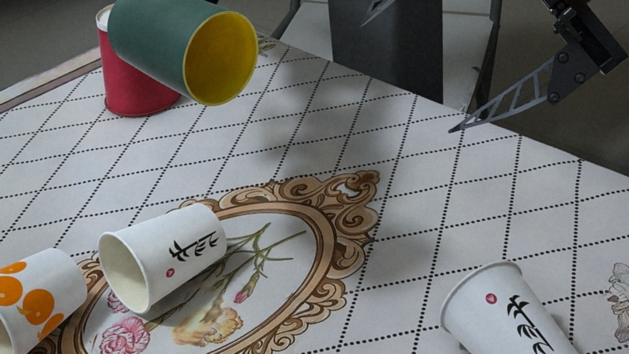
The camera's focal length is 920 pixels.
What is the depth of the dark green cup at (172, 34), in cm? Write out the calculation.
Real span ~ 11.8 cm
Opposite edges: (113, 5), (252, 74)
Apparent span = sqrt((252 - 113)**2 + (74 - 5)**2) = 155 px
Distance = focal length * real span / apparent span = 920 * 11.8 / 155 = 70.0 cm
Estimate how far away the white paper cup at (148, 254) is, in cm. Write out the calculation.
Real span ~ 10.7 cm
Opposite edges: (108, 284), (210, 209)
Apparent span = sqrt((210 - 108)**2 + (284 - 209)**2) = 127 px
Distance = focal length * real span / apparent span = 920 * 10.7 / 127 = 77.5 cm
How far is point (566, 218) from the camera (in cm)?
81.5
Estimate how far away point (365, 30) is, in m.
1.152
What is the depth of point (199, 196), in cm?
89.1
